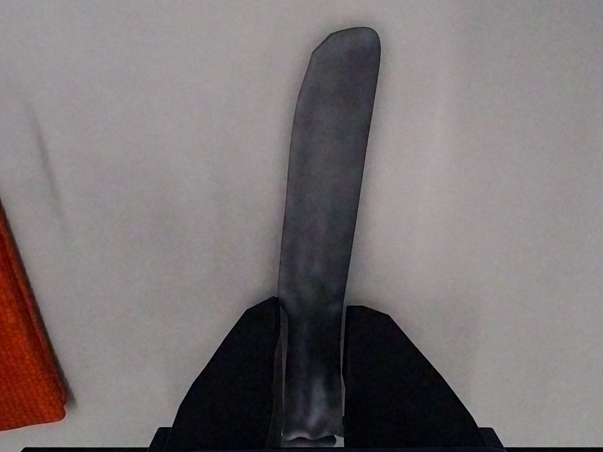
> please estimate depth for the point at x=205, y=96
about 9.1cm
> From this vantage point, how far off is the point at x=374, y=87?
about 7.7cm
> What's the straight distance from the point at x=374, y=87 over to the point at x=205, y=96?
about 4.2cm
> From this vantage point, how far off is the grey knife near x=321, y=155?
about 8.1cm
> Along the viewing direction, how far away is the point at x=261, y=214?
about 10.1cm
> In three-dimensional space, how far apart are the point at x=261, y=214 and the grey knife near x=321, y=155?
about 2.8cm
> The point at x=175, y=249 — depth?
about 10.4cm
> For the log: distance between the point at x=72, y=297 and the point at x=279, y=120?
about 8.2cm
